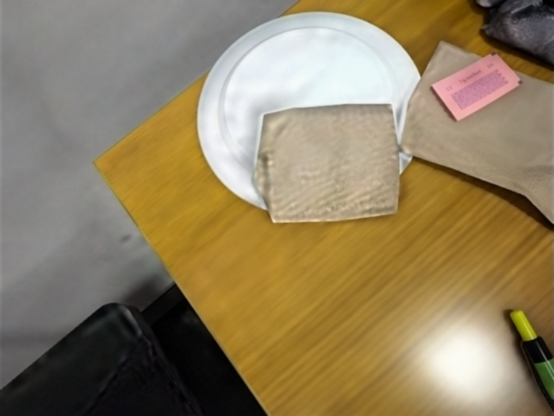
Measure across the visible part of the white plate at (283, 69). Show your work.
Actual size ≈ 19.0 cm
Edges: (197, 133), (419, 74)
Size in pixels = √((419 − 197)² + (133 − 74)²) = 230 px
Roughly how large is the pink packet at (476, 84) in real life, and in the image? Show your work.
Actual size ≈ 5.9 cm
Edges: (444, 103), (509, 67)
Size in pixels = √((509 − 444)² + (103 − 67)²) = 74 px
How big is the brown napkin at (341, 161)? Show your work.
Actual size ≈ 10.7 cm
Edges: (256, 166), (399, 159)
Size in pixels = √((399 − 256)² + (166 − 159)²) = 143 px
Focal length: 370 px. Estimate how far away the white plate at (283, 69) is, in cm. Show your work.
Distance from the camera = focal length × actual size / size in pixels = 370 × 19.0 / 230 = 30.6 cm
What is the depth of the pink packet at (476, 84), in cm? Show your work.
Distance from the camera = focal length × actual size / size in pixels = 370 × 5.9 / 74 = 29.5 cm
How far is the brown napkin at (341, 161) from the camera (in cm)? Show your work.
Distance from the camera = focal length × actual size / size in pixels = 370 × 10.7 / 143 = 27.7 cm
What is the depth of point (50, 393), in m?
0.269
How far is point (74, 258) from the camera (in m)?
0.567
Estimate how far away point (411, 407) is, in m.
0.238
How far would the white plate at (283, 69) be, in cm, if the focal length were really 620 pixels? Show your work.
Distance from the camera = focal length × actual size / size in pixels = 620 × 19.0 / 230 = 51.2 cm
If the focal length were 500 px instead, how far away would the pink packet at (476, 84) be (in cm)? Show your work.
Distance from the camera = focal length × actual size / size in pixels = 500 × 5.9 / 74 = 39.9 cm
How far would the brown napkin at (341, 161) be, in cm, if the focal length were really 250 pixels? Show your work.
Distance from the camera = focal length × actual size / size in pixels = 250 × 10.7 / 143 = 18.7 cm
